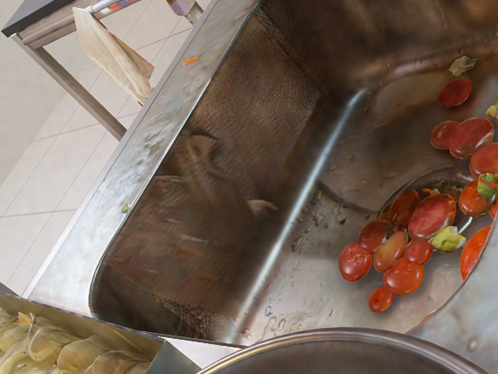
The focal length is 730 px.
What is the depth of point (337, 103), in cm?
84.7
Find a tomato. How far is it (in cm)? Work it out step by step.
Pixel: (473, 129)
Edge pixels: (431, 143), (493, 135)
Size in pixels = sqrt((493 - 431)^2 + (143 - 135)^2) = 63 px
True size: about 6.1 cm
Depth = focal length * true size / size in pixels = 730 * 6.1 / 63 = 70.7 cm
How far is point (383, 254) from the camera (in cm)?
65.0
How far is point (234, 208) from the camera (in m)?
0.76
